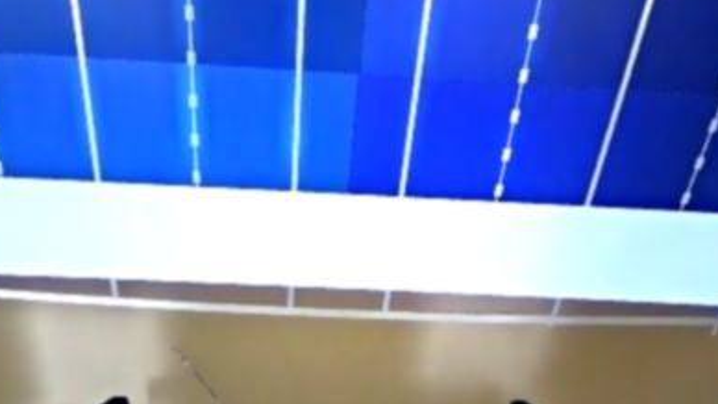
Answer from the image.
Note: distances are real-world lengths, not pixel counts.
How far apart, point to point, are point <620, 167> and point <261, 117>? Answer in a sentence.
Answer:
A string stretched from point <620, 167> to point <261, 117> would measure 0.066 m.
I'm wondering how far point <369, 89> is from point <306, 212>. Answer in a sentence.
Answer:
The distance from point <306, 212> to point <369, 89> is 0.025 m.
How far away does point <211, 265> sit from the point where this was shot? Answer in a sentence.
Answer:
Relative to the camera, point <211, 265> sits at a depth of 0.096 m.
